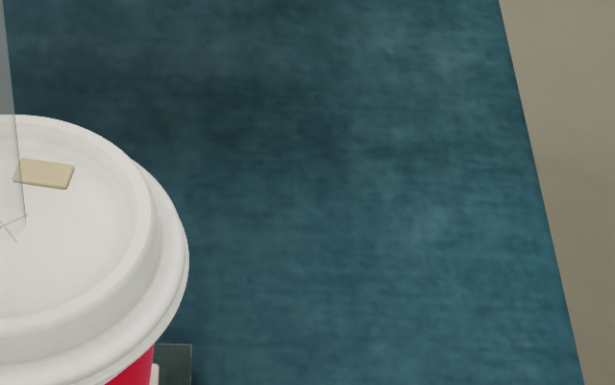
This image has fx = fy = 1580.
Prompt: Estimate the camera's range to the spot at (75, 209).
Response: 37.4 centimeters.

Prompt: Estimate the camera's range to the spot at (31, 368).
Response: 34.7 centimeters.

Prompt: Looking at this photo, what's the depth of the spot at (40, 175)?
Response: 38.0 centimeters.

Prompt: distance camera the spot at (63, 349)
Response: 34.9 centimeters.

